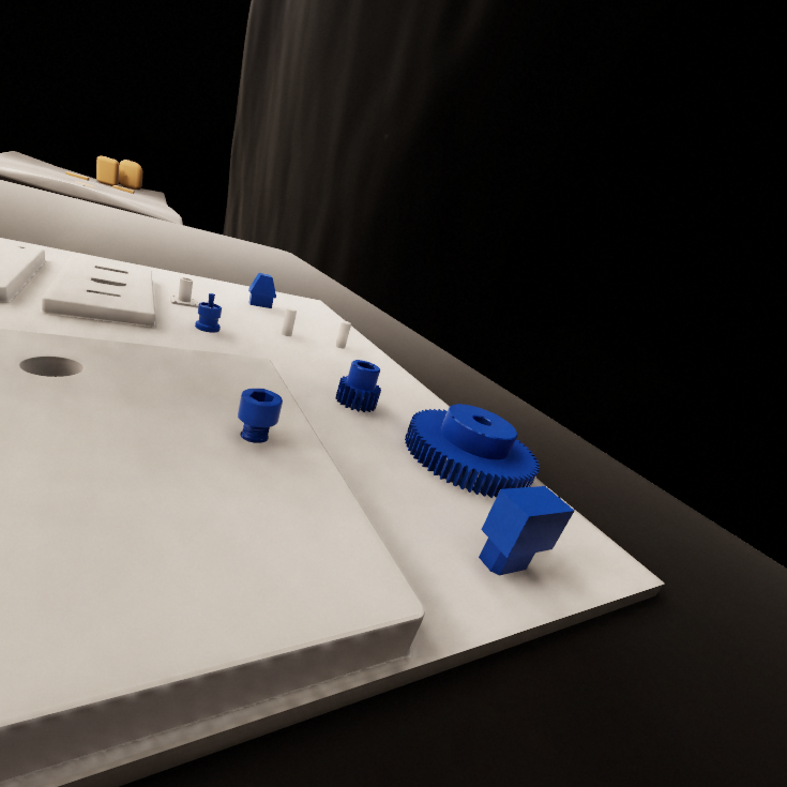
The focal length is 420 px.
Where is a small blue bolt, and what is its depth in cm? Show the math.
Pixel: (261, 405)
Endpoints: (252, 443), (263, 388)
Apparent span = √((263 − 252)² + (443 − 388)²) = 56 px
Physical span ≈ 1.8 cm
Distance from the camera = focal length × physical span / apparent span = 420 × 1.8 / 56 = 13.5 cm
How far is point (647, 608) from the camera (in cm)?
14.7
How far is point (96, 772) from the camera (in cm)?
6.4
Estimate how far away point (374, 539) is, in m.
0.108
